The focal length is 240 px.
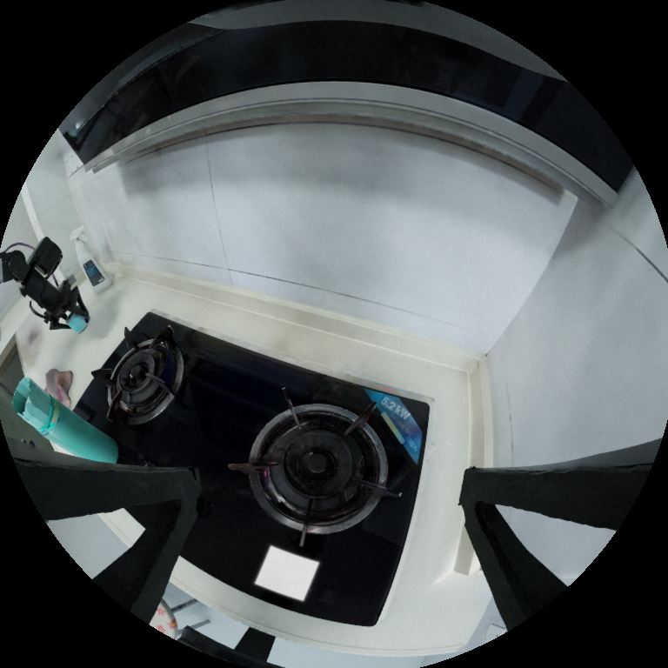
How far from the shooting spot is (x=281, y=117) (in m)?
0.236

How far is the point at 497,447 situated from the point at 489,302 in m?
0.248

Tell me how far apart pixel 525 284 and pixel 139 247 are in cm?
97.0

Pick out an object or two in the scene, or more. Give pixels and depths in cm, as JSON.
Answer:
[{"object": "pan support", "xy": [257, 470], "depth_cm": 28.9}, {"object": "teal thermos flask", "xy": [99, 444], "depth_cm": 23.0}, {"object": "stove burner", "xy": [347, 454], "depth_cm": 31.7}]

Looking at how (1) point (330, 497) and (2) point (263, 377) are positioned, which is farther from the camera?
(2) point (263, 377)

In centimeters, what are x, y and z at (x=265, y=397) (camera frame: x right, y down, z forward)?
(-12.0, 11.2, 39.5)

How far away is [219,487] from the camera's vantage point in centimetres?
28.2

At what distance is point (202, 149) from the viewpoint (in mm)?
288

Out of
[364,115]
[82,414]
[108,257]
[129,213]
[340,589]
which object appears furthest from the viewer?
[108,257]

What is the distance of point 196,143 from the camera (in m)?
0.281

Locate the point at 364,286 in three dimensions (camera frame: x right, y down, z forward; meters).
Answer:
(0.054, -0.086, 0.421)

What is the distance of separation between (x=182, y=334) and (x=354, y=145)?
51.0 centimetres

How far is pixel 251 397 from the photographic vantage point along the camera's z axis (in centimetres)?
39.2

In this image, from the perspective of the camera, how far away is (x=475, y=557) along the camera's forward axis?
18.7 centimetres

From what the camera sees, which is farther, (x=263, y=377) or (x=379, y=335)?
(x=379, y=335)

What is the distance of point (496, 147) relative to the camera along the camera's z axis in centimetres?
13.6

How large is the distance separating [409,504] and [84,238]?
114.5cm

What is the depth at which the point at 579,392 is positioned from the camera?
0.520 feet
